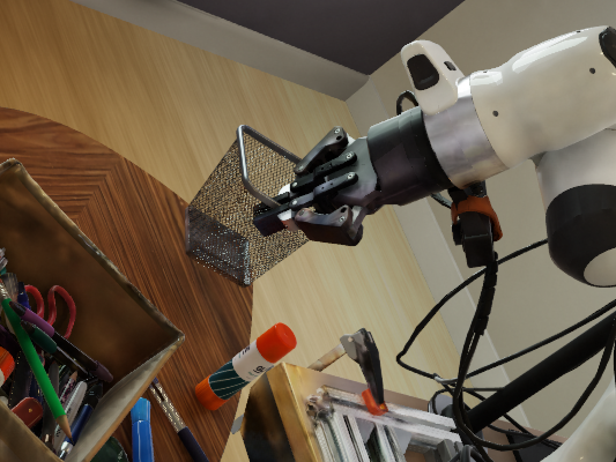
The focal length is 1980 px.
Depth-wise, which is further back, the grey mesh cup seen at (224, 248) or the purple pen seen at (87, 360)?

That would be the grey mesh cup.

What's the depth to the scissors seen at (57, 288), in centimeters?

Maybe 159 cm.

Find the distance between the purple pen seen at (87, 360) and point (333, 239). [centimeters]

Approximately 25 cm.

